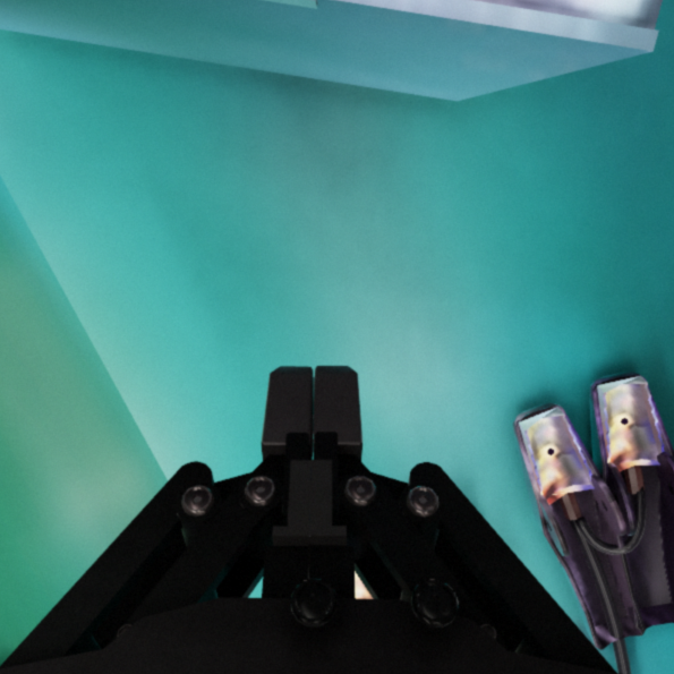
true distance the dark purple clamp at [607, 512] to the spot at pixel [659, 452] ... 0.031 meters
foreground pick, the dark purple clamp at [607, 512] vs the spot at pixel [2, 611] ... The dark purple clamp at [607, 512]
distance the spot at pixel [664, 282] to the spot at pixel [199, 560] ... 0.217 meters
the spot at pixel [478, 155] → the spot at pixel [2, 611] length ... 0.290 meters
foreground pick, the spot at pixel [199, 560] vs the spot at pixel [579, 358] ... The spot at pixel [199, 560]
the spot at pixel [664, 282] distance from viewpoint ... 0.248 meters
